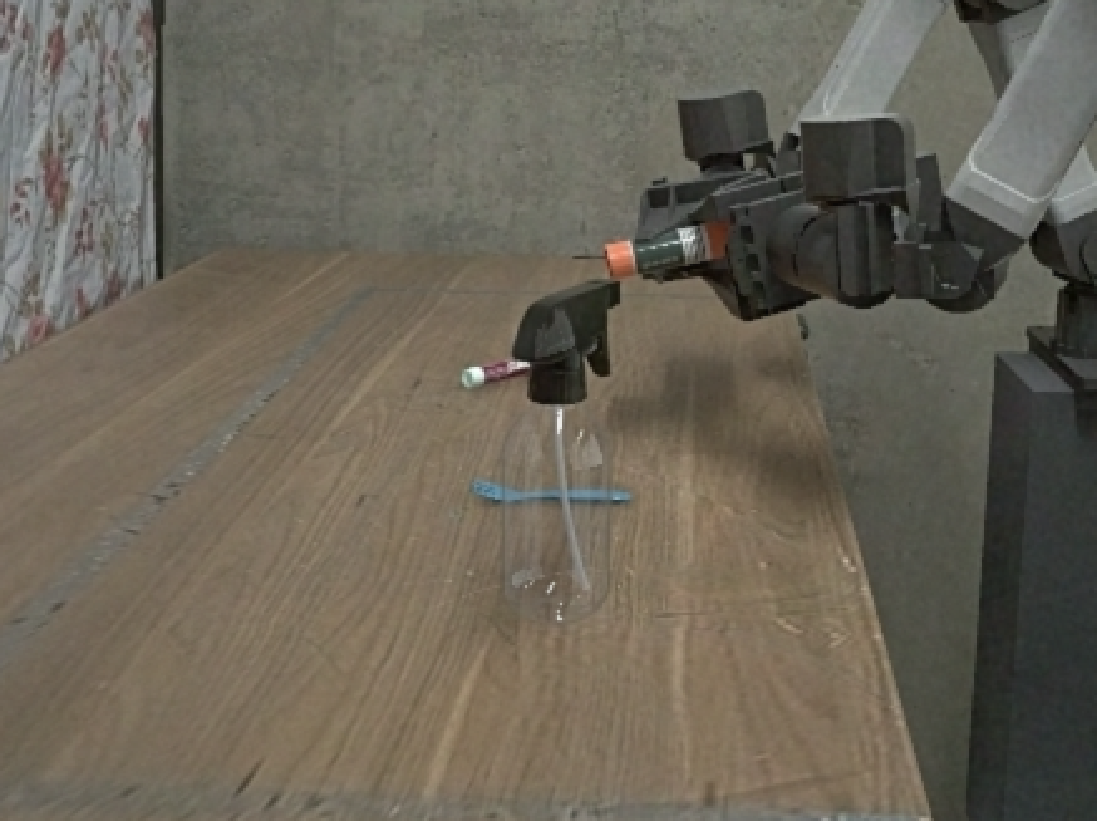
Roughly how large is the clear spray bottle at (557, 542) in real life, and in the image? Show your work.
Physical size ~ 12.0 cm
Edges: (557, 404), (557, 625)
Apparent size = 625 - 404 = 221 px
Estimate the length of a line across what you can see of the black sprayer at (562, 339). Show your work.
Physical size ~ 6.4 cm
Edges: (554, 403), (570, 286)
Apparent size = sqrt((570 - 554)**2 + (403 - 286)**2) = 118 px
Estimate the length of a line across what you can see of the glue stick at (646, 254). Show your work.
Physical size ~ 7.8 cm
Edges: (607, 263), (709, 241)
Apparent size = sqrt((709 - 607)**2 + (263 - 241)**2) = 104 px
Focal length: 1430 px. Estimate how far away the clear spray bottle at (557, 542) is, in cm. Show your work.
Depth = focal length * physical size / apparent size = 1430 * 12.0 / 221 = 77.6 cm
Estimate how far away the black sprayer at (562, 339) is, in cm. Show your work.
Depth = focal length * physical size / apparent size = 1430 * 6.4 / 118 = 77.6 cm
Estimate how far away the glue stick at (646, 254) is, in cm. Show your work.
Depth = focal length * physical size / apparent size = 1430 * 7.8 / 104 = 107.2 cm
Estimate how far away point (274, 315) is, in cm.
148.7
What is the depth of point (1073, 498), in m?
1.299
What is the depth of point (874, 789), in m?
0.631
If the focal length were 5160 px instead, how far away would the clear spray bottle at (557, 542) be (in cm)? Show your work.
Depth = focal length * physical size / apparent size = 5160 * 12.0 / 221 = 280.2 cm
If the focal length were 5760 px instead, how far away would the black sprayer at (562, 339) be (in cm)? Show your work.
Depth = focal length * physical size / apparent size = 5760 * 6.4 / 118 = 312.4 cm
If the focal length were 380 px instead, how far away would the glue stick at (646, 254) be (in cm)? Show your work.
Depth = focal length * physical size / apparent size = 380 * 7.8 / 104 = 28.5 cm
